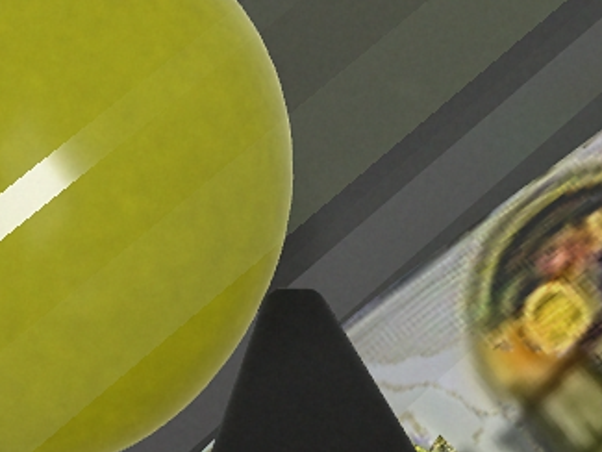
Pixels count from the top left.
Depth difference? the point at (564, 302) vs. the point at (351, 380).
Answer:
~0.093 m
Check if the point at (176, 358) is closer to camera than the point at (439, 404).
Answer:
Yes
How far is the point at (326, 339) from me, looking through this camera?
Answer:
~0.106 m
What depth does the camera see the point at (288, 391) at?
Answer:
~0.097 m
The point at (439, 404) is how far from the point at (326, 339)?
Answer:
~0.084 m
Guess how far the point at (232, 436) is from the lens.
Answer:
~0.090 m
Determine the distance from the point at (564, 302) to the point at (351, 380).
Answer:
~0.099 m
